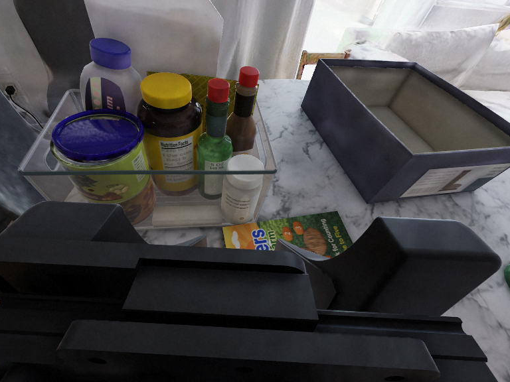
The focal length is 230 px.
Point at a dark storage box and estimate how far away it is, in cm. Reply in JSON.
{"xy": [367, 123], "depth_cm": 38.4}
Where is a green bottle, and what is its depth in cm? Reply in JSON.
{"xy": [212, 145], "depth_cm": 28.6}
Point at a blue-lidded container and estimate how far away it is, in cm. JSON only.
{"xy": [91, 137], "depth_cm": 24.0}
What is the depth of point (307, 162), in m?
0.458
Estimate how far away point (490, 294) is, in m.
0.332
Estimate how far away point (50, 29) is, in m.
0.968
